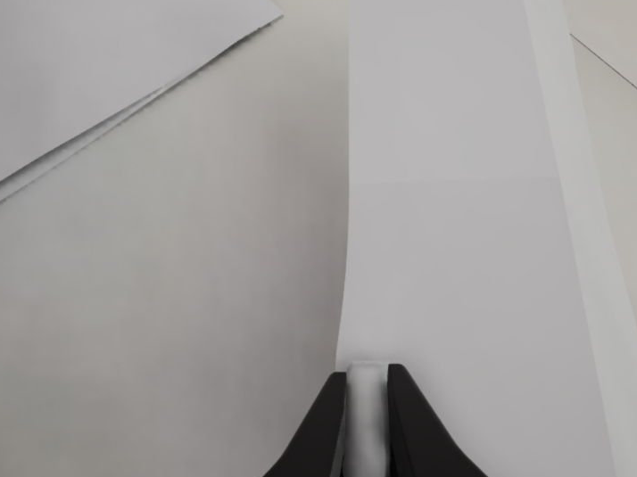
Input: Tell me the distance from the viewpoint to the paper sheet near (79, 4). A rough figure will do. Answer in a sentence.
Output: The camera is 0.42 m from the paper sheet near (79, 4).
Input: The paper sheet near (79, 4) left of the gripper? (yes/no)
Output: Yes
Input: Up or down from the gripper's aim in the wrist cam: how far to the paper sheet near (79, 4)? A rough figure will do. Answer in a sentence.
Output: It's 0.05 m up.
